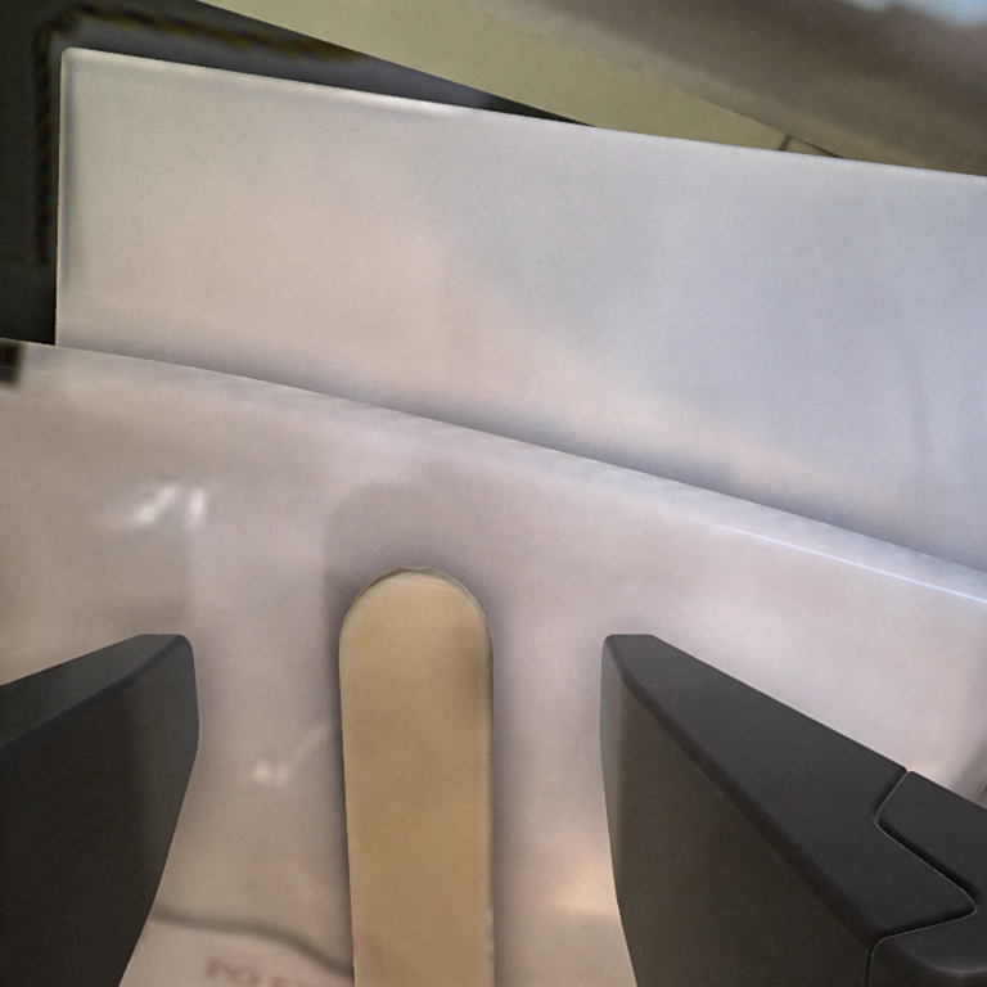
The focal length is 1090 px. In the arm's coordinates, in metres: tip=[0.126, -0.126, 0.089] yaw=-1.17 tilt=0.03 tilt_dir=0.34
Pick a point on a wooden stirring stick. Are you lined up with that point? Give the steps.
Wooden stirring stick: at (395, 855)
Going straight down, the gripper lands at: (404, 673)
Gap right in the image ≈ -0.001 m
Gap up in the image ≈ -0.019 m
Image right, in the arm's axes = (cos(yaw), sin(yaw)) = (cos(-1.17), sin(-1.17)) = (0.390, -0.921)
Image up, in the arm's axes = (-sin(yaw), cos(yaw)) = (0.921, 0.390)
Move = gap right × image right + gap up × image up = -0.001 × (0.390, -0.921) + (-0.019) × (0.921, 0.390) = (-0.018, -0.006) m
Target = tip + move = (0.126, -0.126) + (-0.018, -0.006) = (0.108, -0.132) m
Distance to move = √((-0.018)² + (-0.006)²) = 0.019 m
Lined up (within 0.02 m)? 0.019 < 0.02, so yes
